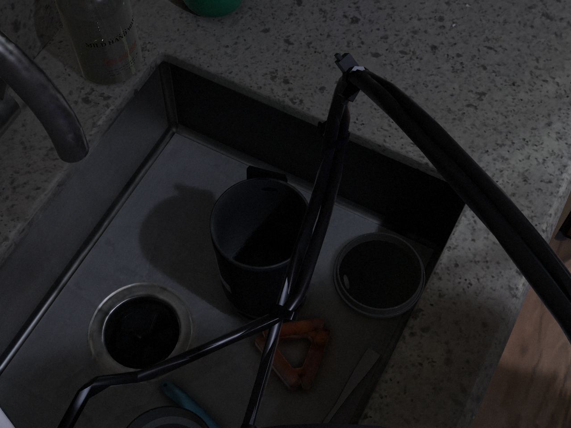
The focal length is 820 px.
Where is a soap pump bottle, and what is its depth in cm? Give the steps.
Pixel: (107, 59)
Opposite edges: (70, 45), (136, 30)
Size in pixels = sqrt((136 - 70)^2 + (45 - 30)^2) = 68 px
Real size ≈ 7.3 cm
Depth = focal length * real size / size in pixels = 820 * 7.3 / 68 = 88.0 cm
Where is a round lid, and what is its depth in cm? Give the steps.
Pixel: (376, 259)
Opposite edges: (359, 313), (398, 236)
Size in pixels = sqrt((398 - 359)^2 + (313 - 236)^2) = 86 px
Real size ≈ 10.8 cm
Depth = focal length * real size / size in pixels = 820 * 10.8 / 86 = 103.0 cm
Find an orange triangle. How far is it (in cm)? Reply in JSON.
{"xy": [317, 325], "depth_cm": 93.6}
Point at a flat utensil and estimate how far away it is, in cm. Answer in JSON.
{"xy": [362, 371], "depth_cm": 92.0}
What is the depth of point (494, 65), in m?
0.94
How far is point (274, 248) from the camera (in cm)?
95.7
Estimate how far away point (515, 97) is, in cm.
92.1
